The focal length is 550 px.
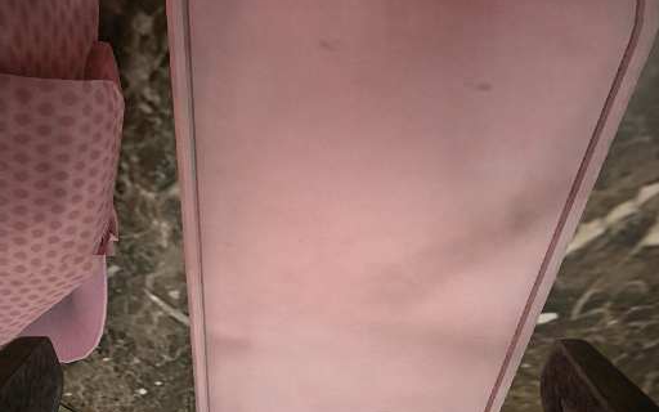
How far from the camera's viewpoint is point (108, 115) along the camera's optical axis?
113mm

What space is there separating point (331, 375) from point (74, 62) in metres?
0.10

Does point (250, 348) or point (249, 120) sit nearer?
point (249, 120)

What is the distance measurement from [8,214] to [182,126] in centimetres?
4.2

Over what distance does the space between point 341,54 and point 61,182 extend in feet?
0.21

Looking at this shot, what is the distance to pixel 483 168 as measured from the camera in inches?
4.52

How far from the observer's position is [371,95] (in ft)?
0.35

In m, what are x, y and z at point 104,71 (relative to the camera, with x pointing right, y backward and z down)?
(-0.048, -0.116, -0.029)

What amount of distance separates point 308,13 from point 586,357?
0.251 feet

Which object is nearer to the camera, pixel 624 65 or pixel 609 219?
pixel 624 65

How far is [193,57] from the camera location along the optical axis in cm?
10.4

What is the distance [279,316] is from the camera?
0.14 metres

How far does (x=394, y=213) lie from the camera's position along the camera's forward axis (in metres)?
0.12

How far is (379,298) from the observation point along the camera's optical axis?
13.7cm

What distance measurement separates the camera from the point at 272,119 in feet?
0.36

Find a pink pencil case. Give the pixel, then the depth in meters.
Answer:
[385, 260], 0.130 meters

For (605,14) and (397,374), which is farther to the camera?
(397,374)

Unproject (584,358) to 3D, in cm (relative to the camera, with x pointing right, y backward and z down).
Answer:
(4.3, -9.5, 2.6)
